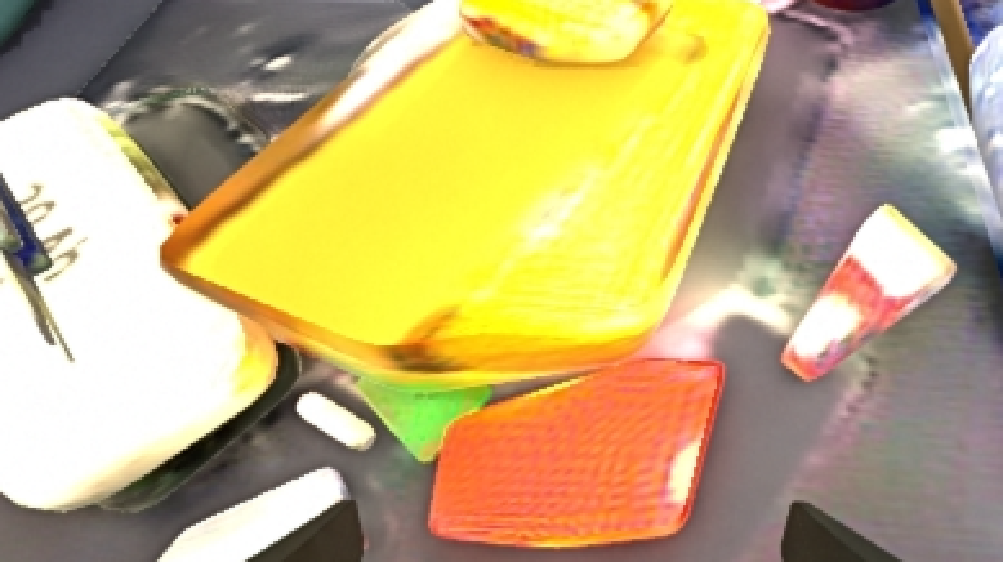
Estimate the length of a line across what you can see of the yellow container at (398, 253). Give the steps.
Real size: about 13.4 cm
Opposite edges: (322, 99), (693, 242)
Size in the image = sqrt((693 - 322)^2 + (242 - 99)^2) = 398 px
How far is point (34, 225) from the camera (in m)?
0.173
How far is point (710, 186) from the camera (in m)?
0.167
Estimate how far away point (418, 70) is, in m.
0.186
